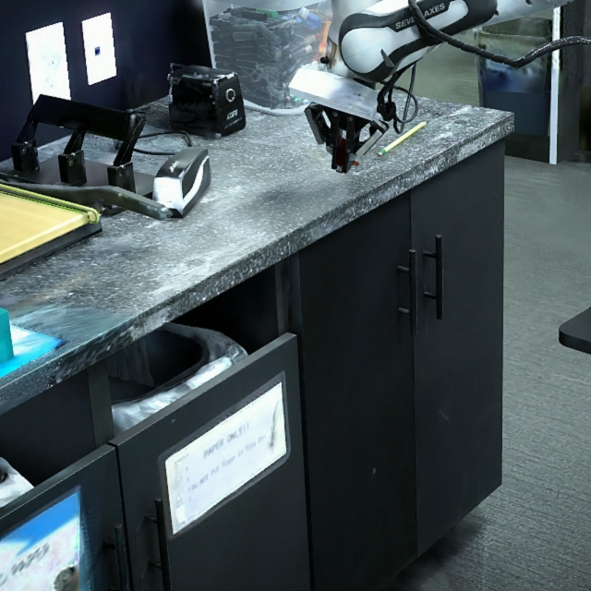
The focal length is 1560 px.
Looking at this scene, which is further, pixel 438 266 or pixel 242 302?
pixel 438 266

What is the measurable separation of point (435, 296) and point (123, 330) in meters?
0.767

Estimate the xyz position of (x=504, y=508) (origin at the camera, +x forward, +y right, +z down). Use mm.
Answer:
(3192, 427, 435)

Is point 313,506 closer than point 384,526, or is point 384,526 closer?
point 313,506

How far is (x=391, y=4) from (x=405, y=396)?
788 mm

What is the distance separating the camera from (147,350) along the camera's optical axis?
8.146 ft

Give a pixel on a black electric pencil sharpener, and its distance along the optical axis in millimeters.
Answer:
(216, 109), 2687 millimeters

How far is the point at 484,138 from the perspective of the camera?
270.7cm

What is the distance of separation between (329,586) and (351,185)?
0.684 meters

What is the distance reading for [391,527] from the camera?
276.2 cm

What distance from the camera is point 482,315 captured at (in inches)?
112.67

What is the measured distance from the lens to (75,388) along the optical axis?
209.4 centimetres

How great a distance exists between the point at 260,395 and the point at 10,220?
0.454 meters

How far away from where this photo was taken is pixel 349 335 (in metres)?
2.513

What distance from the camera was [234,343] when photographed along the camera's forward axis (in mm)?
2387

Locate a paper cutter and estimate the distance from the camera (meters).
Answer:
[67, 220], 2.255 meters

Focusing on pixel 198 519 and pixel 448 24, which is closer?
pixel 448 24

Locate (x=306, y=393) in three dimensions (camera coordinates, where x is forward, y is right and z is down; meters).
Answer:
(2.448, 0.017, 0.154)

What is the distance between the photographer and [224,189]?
2.484 m
